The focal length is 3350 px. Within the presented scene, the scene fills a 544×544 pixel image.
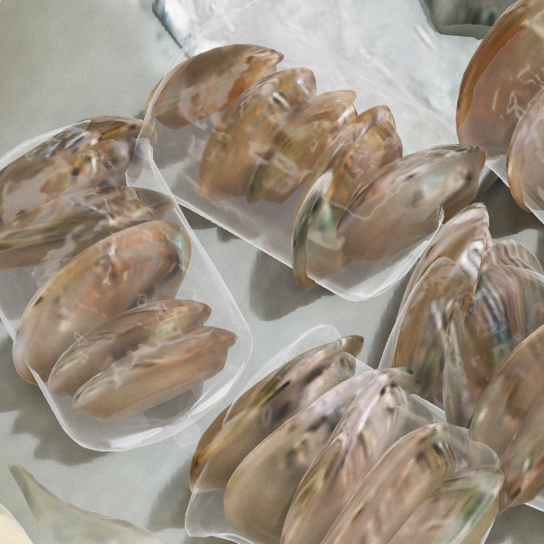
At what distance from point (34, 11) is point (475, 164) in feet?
0.911

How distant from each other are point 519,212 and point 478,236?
108 millimetres

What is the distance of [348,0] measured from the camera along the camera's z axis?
1.784 m

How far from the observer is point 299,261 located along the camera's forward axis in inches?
65.48

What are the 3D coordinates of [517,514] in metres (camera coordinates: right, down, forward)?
(0.123, 0.121, 1.678)

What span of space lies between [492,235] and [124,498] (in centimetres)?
23.4

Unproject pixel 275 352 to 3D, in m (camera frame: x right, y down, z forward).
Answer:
(0.002, 0.042, 1.722)

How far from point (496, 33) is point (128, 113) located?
0.738 ft

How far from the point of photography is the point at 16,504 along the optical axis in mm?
1705

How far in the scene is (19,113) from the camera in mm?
1787

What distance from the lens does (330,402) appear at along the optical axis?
1.600 meters

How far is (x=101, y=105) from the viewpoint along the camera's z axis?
1784 millimetres

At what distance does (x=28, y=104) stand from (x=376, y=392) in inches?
11.74

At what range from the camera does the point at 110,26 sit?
180.1 cm

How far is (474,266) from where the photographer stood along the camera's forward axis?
1.623 m

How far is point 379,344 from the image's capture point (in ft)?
5.637

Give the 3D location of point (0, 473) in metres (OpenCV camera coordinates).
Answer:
(-0.139, 0.103, 1.713)
